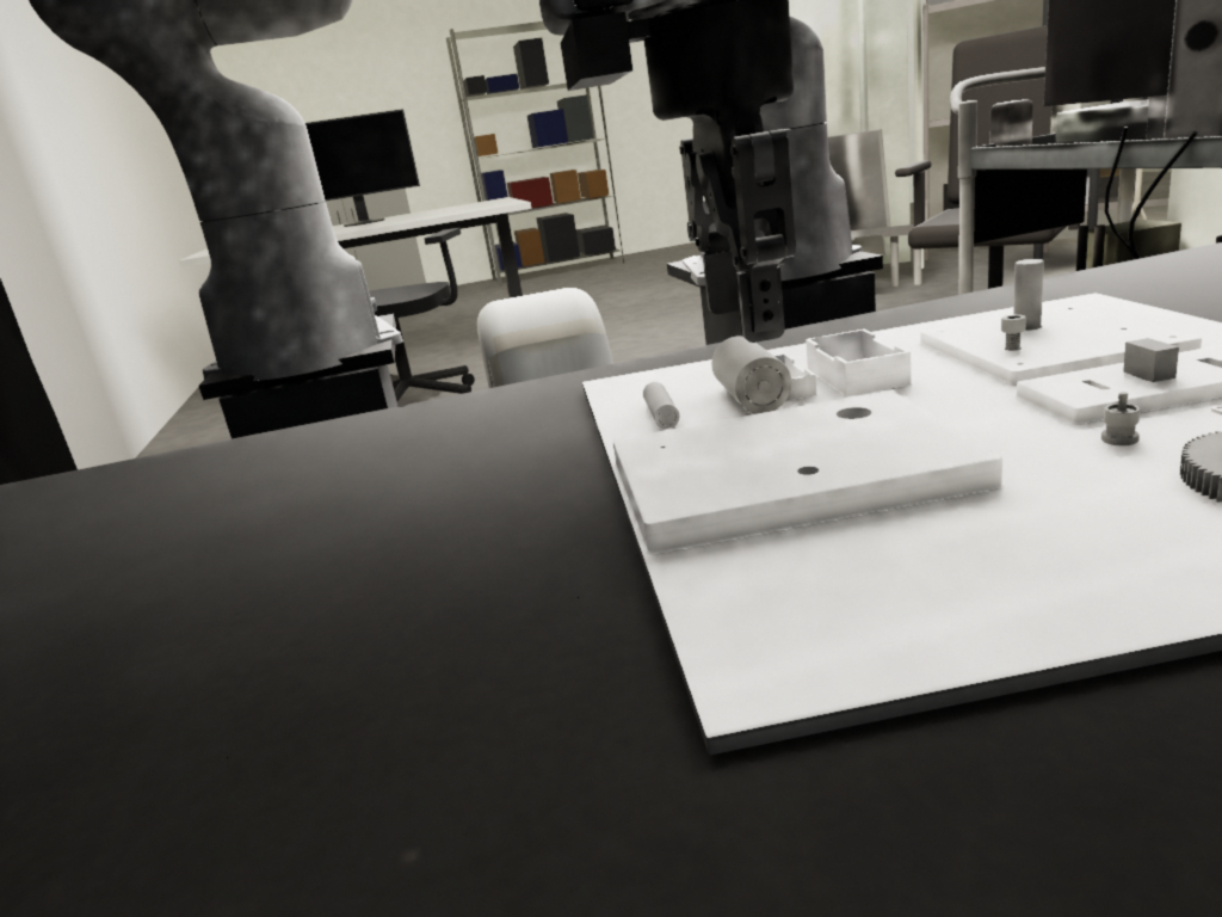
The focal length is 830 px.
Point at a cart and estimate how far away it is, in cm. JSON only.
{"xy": [1053, 190], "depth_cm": 168.7}
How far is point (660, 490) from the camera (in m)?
0.36
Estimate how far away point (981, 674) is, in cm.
23.8
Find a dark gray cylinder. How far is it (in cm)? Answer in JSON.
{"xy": [1031, 306], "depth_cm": 51.4}
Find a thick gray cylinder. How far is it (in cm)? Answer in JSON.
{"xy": [769, 376], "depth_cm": 46.6}
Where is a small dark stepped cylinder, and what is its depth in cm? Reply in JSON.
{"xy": [1123, 430], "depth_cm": 36.3}
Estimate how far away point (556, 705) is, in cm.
26.4
